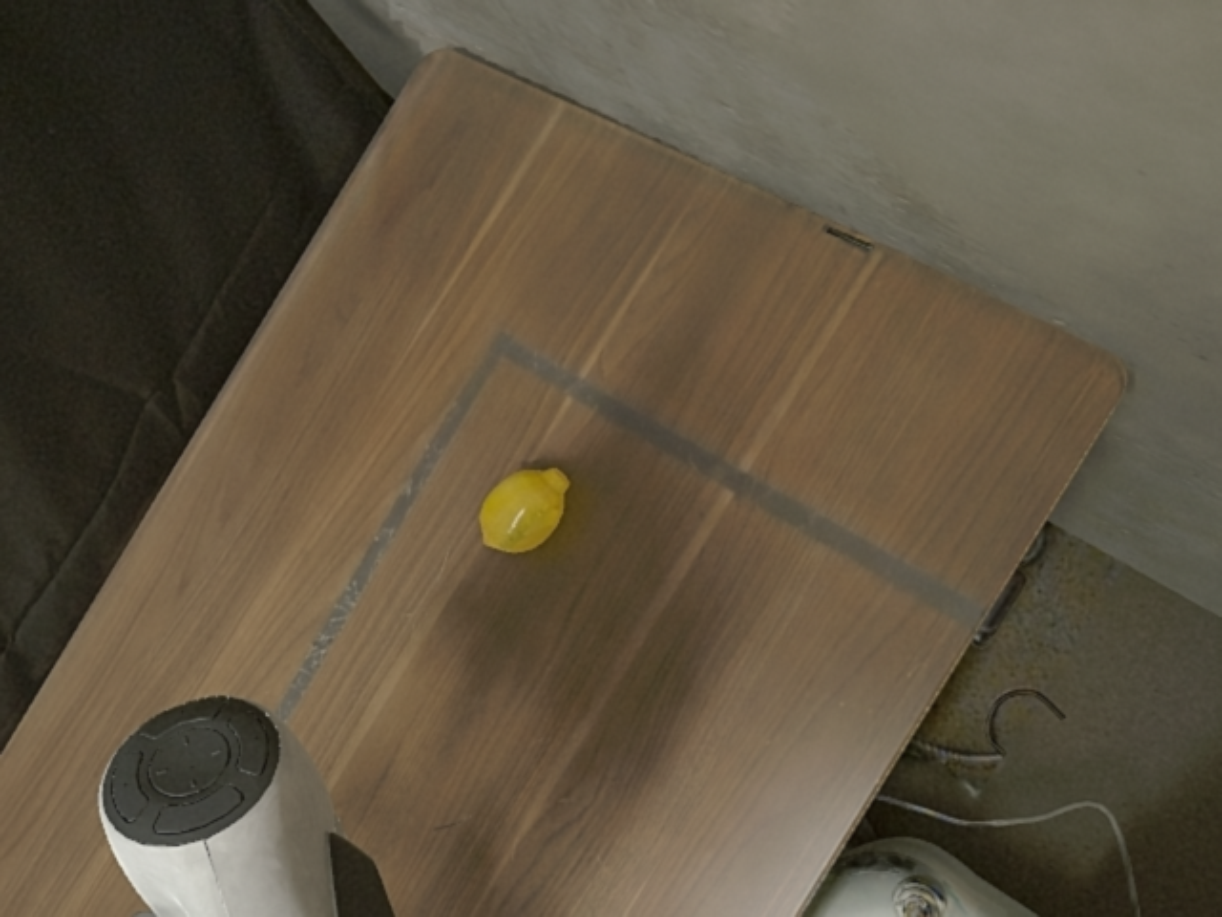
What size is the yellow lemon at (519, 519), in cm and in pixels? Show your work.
Actual size ≈ 7.0 cm
Opposite edges: (513, 552), (530, 470)
Apparent size = √((530 - 513)² + (552 - 470)²) = 84 px
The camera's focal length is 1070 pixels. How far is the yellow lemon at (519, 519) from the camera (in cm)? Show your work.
Distance = focal length · actual size / apparent size = 1070 · 7.0 / 84 = 89.2 cm
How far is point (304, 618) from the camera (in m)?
1.005
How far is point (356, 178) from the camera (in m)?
1.089
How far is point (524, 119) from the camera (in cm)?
103.2
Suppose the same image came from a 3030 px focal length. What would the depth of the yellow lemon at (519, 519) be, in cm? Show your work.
Distance = focal length · actual size / apparent size = 3030 · 7.0 / 84 = 252.5 cm
